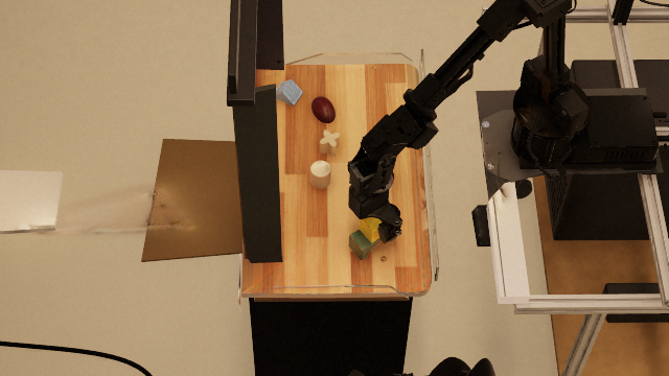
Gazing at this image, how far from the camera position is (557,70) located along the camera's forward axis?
5.136 feet

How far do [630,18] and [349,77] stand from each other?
471 mm

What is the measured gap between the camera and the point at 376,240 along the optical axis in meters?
1.63

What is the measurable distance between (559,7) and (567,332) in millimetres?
788

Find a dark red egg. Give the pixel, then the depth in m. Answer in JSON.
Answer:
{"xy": [321, 112], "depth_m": 1.766}

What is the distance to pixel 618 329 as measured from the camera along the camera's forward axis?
6.563 feet

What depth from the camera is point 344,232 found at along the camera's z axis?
1666 mm

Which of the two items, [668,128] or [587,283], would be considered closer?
[668,128]

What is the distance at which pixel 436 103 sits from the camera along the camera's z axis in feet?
4.75

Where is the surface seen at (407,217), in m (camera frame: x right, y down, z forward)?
(0.101, 0.041, 1.681)

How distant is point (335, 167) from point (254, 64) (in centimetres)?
39.4

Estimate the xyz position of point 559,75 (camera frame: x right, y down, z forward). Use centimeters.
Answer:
(29.1, -14.5, 156.3)

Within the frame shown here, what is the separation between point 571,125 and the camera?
1592 mm

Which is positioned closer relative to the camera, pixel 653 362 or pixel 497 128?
pixel 497 128

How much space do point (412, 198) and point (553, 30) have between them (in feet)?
1.14

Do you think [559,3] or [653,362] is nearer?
[559,3]

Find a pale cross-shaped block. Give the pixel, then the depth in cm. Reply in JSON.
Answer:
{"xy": [330, 141], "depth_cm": 172.2}

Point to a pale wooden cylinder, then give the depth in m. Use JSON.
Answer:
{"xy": [317, 173], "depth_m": 1.683}

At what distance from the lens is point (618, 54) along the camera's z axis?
6.035 feet

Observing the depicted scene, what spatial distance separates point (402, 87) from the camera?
5.939 ft

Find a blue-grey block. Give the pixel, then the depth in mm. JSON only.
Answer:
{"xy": [293, 96], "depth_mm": 1786}
